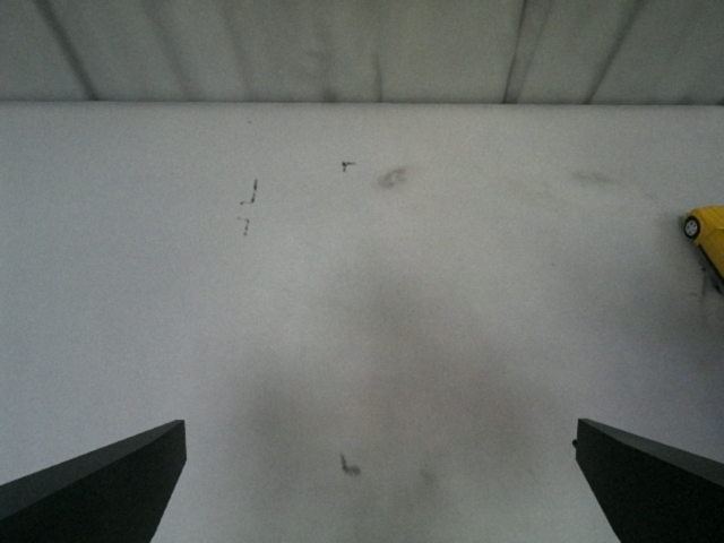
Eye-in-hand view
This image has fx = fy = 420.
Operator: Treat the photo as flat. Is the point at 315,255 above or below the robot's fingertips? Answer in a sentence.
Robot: In the photo, the point at 315,255 is above the robot's fingertips.
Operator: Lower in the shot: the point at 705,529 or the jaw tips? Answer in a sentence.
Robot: In the shot, the point at 705,529 appears lower than the jaw tips.
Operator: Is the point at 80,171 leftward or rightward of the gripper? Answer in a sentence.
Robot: I'm going with left.
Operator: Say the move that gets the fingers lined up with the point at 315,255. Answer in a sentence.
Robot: Correction is 3.8 cm left and 2.2 cm up.
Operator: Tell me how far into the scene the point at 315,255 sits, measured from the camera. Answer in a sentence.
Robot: It's roughly 32.6 cm from the lens.
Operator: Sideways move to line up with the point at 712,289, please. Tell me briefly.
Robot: 24.9 cm right or so.
